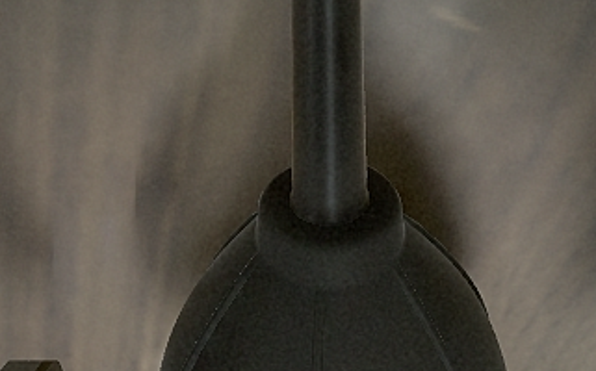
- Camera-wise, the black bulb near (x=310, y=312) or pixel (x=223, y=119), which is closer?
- The black bulb near (x=310, y=312)
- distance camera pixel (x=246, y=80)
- Roughly 13.3 cm
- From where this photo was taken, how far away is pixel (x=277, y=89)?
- Roughly 13.4 cm
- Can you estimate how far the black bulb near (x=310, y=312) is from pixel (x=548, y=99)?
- Roughly 4.7 cm
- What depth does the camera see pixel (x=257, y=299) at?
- Roughly 11.7 cm
